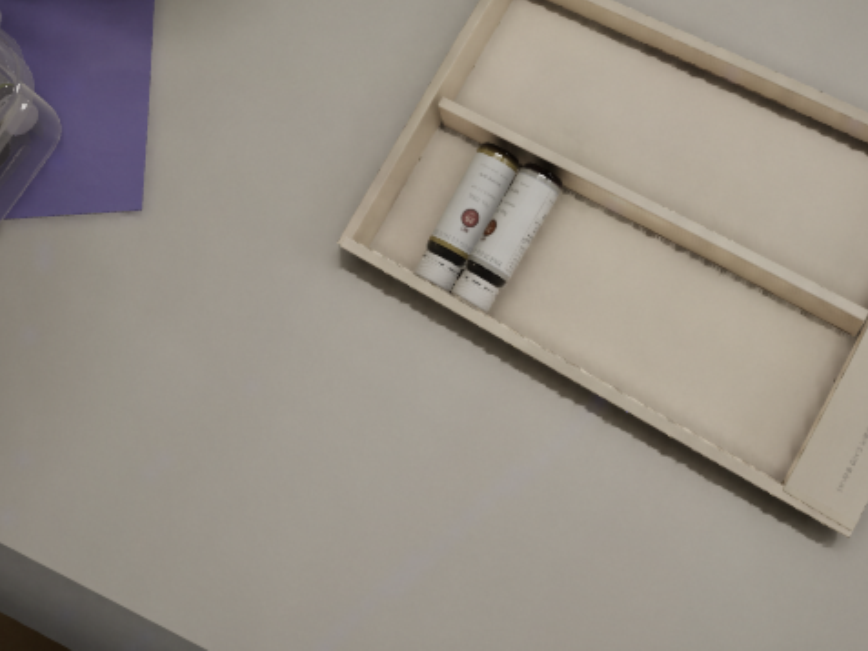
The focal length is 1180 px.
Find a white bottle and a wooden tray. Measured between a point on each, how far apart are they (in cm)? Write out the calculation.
White bottle: pixel (468, 215), depth ≈ 60.3 cm
Wooden tray: pixel (668, 233), depth ≈ 59.6 cm
Gap across the image ≈ 10.1 cm
Depth gap = 60.3 - 59.6 = 0.7 cm
Distance = sqrt(gap across the image^2 + depth gap^2) = sqrt(10.1^2 + 0.7^2) = 10.1 cm
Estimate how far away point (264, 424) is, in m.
0.626
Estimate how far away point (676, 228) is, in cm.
58.4
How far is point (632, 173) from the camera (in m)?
0.616
